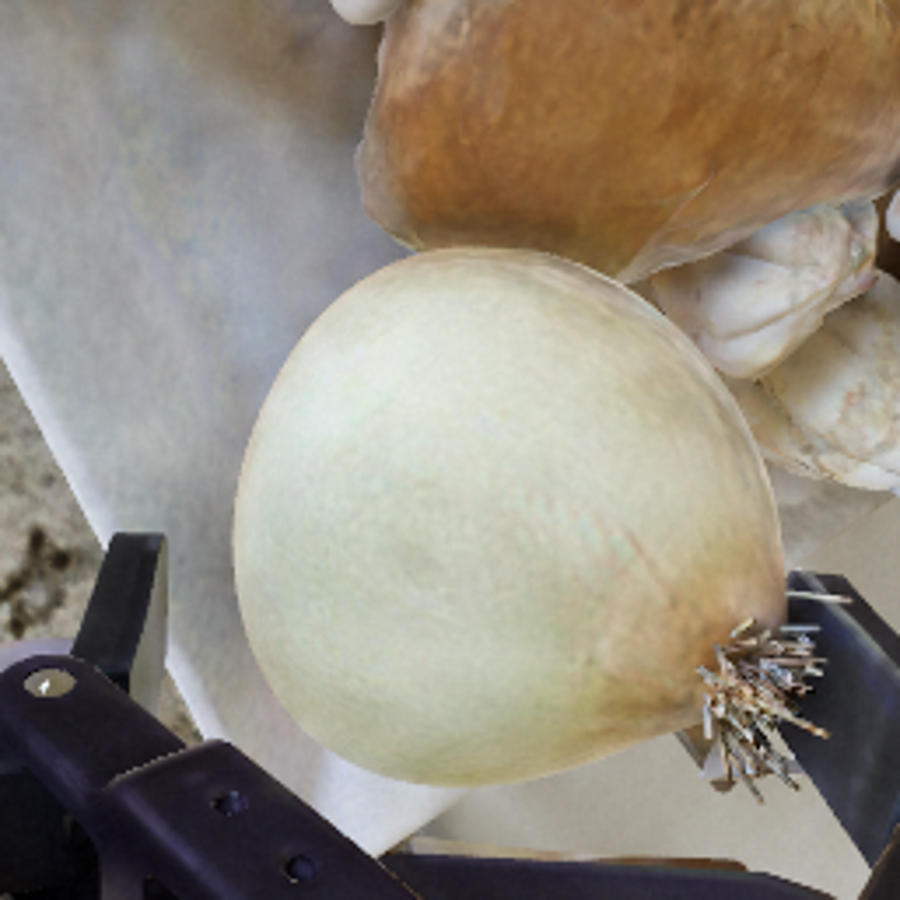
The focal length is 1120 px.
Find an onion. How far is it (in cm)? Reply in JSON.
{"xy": [488, 495], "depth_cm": 14.4}
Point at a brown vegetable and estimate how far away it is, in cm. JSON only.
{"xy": [660, 26], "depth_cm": 16.0}
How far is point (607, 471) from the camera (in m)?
0.143
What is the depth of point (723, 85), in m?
0.170
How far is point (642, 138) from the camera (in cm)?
16.9
